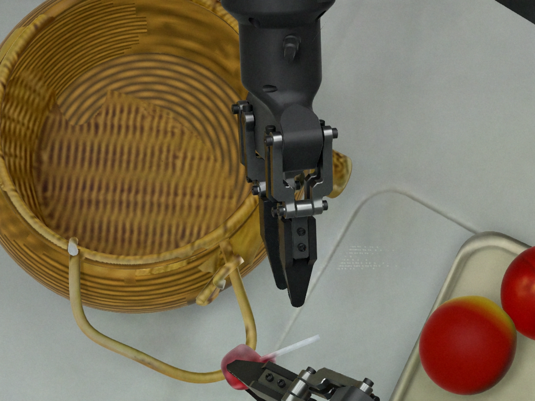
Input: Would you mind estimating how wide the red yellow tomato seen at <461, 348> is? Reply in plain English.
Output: Maybe 0.07 m.
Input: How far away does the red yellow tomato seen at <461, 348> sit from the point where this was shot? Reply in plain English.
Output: I'd estimate 1.39 m.
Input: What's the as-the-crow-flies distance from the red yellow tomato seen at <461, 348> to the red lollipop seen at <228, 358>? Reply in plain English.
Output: It comes to 0.21 m.
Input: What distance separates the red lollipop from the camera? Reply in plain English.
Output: That's 1.26 m.
